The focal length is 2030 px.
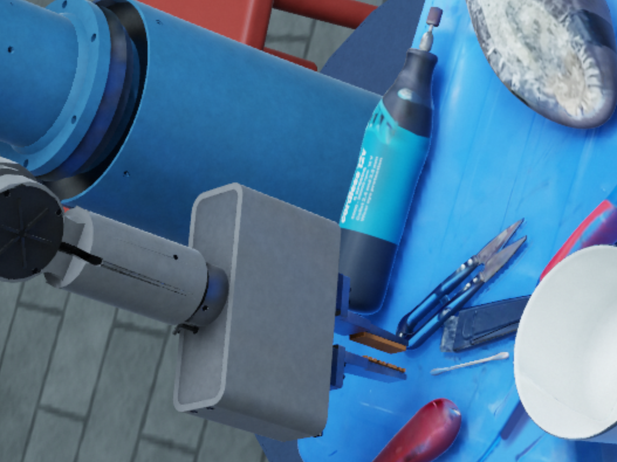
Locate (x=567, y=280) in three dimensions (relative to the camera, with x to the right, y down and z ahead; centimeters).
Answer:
(15.0, 2.9, 118.0)

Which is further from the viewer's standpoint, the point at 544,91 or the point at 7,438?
the point at 7,438

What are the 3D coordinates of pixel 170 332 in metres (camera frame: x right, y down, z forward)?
(-0.170, 0.125, 2.488)

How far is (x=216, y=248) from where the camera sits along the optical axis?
120.5 cm

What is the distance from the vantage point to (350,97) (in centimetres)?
157.3

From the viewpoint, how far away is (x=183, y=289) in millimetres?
1157

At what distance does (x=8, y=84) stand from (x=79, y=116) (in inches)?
2.14

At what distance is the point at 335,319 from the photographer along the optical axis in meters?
1.25

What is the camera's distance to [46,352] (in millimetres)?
2704

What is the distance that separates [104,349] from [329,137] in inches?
44.13

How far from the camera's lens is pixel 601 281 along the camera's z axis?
3.884ft

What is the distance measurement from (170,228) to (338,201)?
13.1cm

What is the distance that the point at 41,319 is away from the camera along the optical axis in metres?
2.74

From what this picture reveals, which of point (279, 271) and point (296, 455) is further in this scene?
point (296, 455)

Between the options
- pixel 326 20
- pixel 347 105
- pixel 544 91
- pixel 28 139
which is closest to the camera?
pixel 544 91

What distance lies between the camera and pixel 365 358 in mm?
1262

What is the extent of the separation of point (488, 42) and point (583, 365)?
0.23 m
